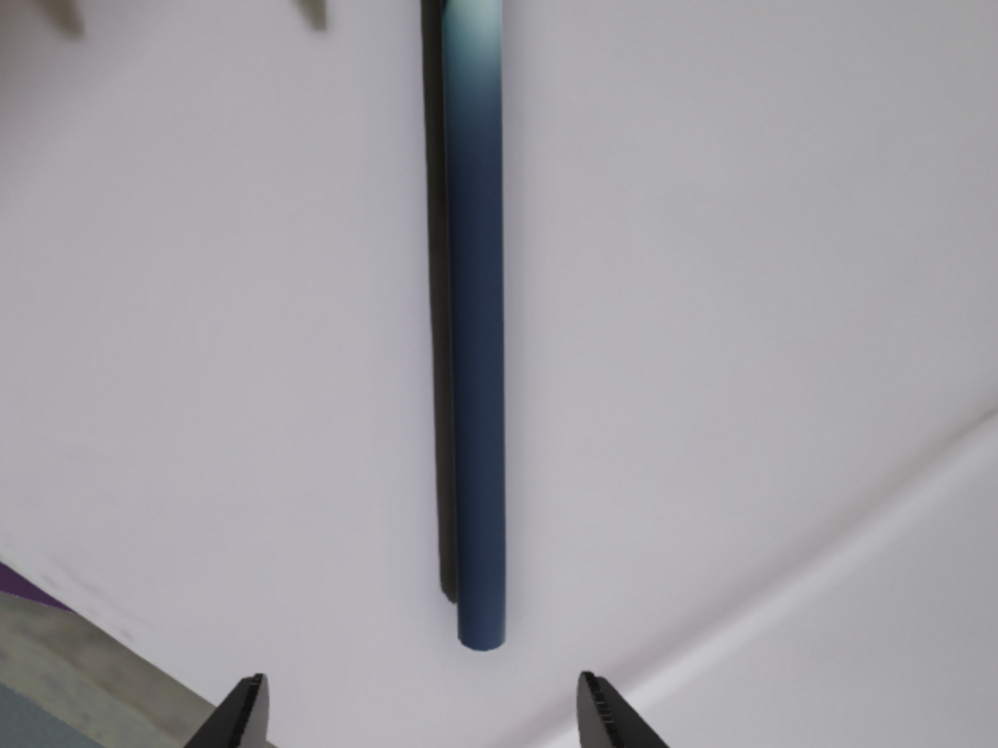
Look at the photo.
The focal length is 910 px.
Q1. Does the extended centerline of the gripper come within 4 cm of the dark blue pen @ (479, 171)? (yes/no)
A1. no

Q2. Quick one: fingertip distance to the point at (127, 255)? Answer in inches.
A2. 3.3 in

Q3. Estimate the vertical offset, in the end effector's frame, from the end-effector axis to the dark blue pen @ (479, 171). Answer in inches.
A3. up: 2.0 in

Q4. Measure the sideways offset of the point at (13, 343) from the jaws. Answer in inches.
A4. left: 2.6 in

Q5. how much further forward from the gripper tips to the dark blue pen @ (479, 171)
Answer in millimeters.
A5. 53 mm

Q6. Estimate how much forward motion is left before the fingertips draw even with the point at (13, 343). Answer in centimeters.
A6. 6.0 cm

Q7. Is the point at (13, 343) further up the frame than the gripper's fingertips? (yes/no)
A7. yes

